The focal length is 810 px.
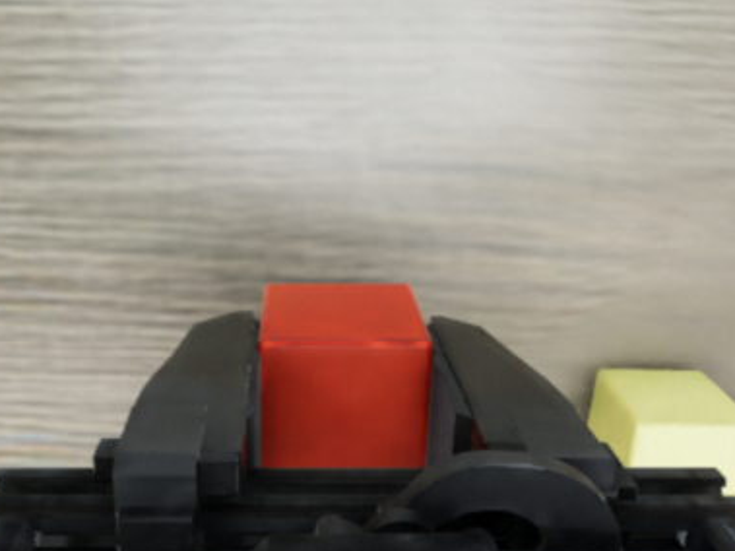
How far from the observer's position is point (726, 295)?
0.709 feet

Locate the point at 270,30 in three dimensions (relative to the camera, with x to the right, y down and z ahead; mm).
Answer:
(-22, -56, 183)

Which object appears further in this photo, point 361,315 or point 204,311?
point 204,311

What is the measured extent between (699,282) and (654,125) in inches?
1.70

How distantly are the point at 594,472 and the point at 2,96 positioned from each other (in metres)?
0.152

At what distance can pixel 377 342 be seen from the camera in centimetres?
13.3

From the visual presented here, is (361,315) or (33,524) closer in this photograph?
(33,524)

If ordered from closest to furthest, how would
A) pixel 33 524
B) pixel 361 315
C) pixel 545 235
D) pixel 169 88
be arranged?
pixel 33 524 < pixel 361 315 < pixel 169 88 < pixel 545 235

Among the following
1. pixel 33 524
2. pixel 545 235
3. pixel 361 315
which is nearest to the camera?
pixel 33 524

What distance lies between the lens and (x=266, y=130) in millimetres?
190

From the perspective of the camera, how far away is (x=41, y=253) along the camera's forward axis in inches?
7.67

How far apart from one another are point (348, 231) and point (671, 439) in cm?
8.9

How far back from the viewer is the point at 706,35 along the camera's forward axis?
19.3 cm

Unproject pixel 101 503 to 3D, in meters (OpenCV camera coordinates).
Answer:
(-0.034, 0.030, 0.102)

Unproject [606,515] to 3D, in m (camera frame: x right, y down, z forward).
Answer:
(0.027, 0.028, 0.096)

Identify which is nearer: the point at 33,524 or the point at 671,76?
the point at 33,524

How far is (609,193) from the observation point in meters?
0.204

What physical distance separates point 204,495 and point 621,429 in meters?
0.128

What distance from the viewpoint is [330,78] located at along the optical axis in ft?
0.616

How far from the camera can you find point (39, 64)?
0.590ft

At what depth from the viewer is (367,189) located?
0.648ft

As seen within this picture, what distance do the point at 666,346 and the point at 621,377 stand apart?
16 millimetres

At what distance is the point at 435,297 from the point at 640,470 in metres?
0.097
